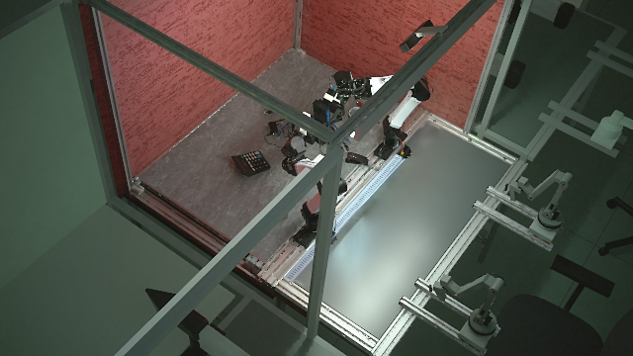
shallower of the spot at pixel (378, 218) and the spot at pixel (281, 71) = the spot at pixel (378, 218)
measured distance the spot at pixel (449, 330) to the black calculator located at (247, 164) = 1.12m
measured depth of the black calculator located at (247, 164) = 3.21m
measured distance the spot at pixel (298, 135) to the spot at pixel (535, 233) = 1.08m
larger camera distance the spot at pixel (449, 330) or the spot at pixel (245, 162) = the spot at pixel (245, 162)
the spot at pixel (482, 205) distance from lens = 3.15m
